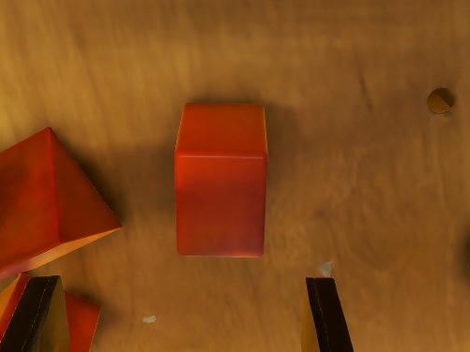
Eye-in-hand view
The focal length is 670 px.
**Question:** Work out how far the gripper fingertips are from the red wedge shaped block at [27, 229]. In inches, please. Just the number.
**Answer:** 2.7

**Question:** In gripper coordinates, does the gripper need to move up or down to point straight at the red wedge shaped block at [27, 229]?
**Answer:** down

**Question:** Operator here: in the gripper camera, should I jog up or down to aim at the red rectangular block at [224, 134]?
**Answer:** up

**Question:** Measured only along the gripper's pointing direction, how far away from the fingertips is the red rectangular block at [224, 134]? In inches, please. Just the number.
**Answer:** 2.0

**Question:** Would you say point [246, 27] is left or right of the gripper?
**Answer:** right

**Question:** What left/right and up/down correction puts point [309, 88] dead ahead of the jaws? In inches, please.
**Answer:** right: 1.5 and up: 1.0

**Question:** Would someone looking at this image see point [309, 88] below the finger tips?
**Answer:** no

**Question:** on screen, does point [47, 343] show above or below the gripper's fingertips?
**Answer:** below

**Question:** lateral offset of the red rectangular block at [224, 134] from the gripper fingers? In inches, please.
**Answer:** right: 0.4

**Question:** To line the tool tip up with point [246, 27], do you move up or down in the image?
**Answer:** up

